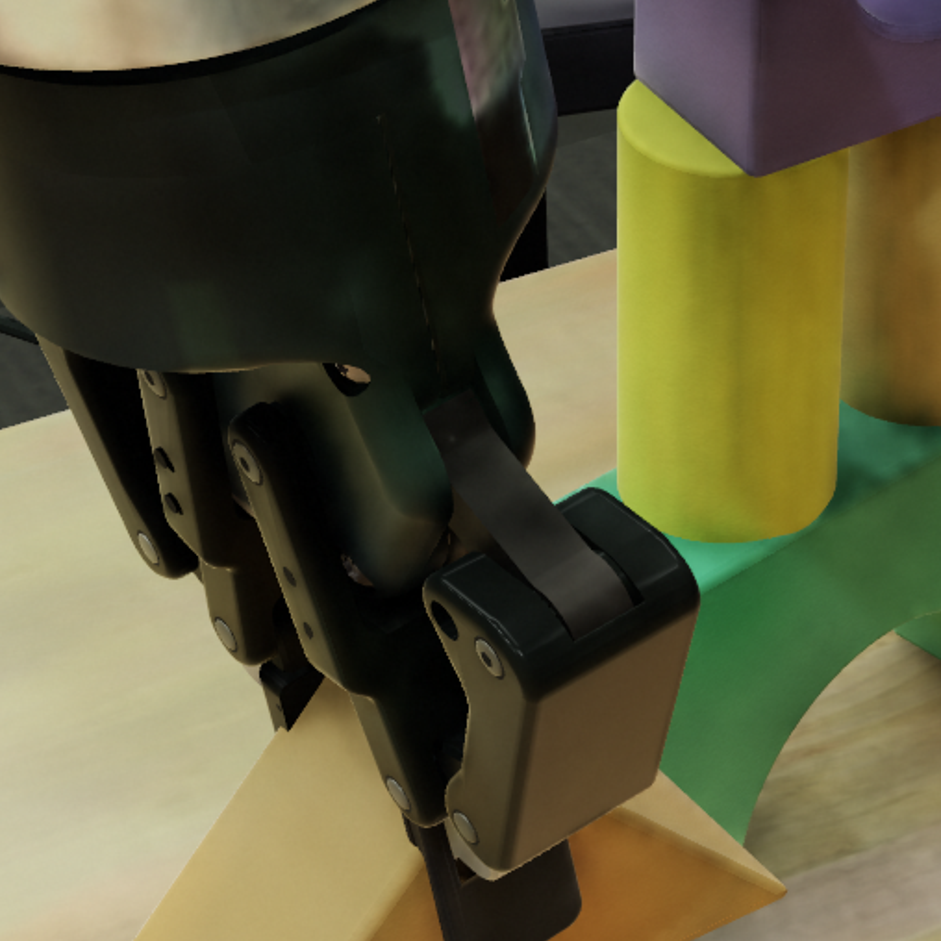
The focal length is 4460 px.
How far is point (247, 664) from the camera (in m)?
0.64
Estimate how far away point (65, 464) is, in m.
0.92
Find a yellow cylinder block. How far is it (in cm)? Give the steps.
Location: (732, 252)
Endpoints: (617, 311), (842, 311)
Apparent size = 842 - 617 = 225 px
Actual size ~ 3.8 cm
Depth = focal length * actual size / apparent size = 4460 * 3.8 / 225 = 75.3 cm
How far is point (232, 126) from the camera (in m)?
0.51
